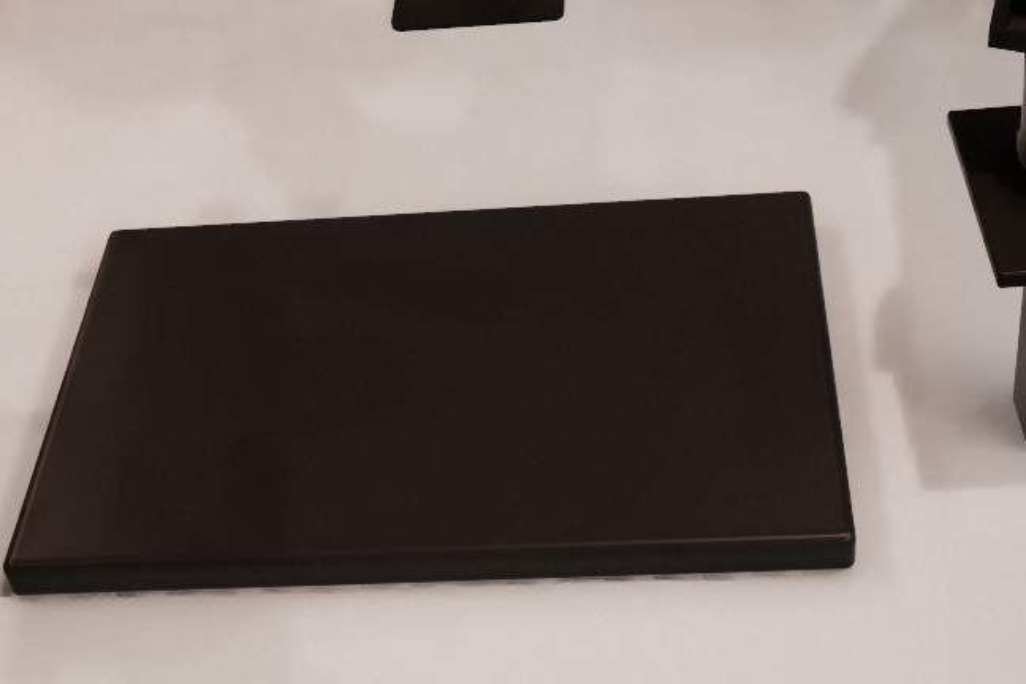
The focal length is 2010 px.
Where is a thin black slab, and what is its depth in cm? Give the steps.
Location: (699, 336)
Endpoints: (53, 407), (834, 379)
Size in the image = √((834 - 53)² + (407 - 379)²) = 782 px
True size ≈ 37.7 cm
Depth = focal length × true size / size in the image = 2010 × 37.7 / 782 = 96.9 cm
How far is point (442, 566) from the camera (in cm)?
88.6
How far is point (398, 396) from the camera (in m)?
0.96
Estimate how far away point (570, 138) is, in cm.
115.8
